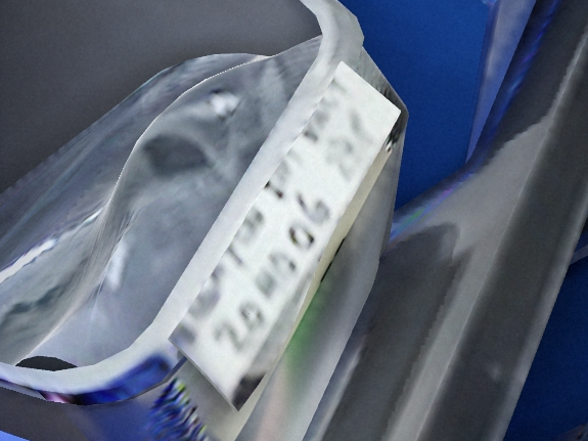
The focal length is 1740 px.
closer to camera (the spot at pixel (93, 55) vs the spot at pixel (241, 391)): the spot at pixel (241, 391)
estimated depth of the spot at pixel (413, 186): 492 millimetres
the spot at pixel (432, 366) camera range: 399 millimetres
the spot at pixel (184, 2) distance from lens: 441 millimetres
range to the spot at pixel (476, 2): 439 millimetres
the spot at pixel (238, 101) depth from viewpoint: 400 millimetres
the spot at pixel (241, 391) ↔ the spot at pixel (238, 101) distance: 81 millimetres
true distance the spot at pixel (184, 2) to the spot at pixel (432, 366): 115 millimetres
